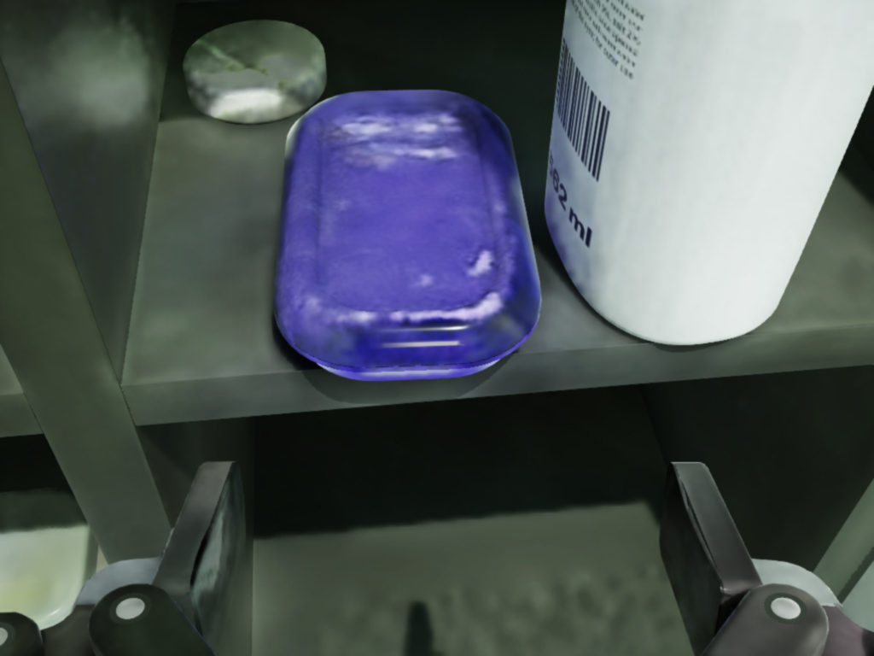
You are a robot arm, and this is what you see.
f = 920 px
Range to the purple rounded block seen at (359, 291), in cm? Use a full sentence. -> Along the camera's viewing axis, the purple rounded block seen at (359, 291) is 23.0 centimeters out.
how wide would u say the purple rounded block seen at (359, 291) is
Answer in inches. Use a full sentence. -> The width of the purple rounded block seen at (359, 291) is 2.6 inches.
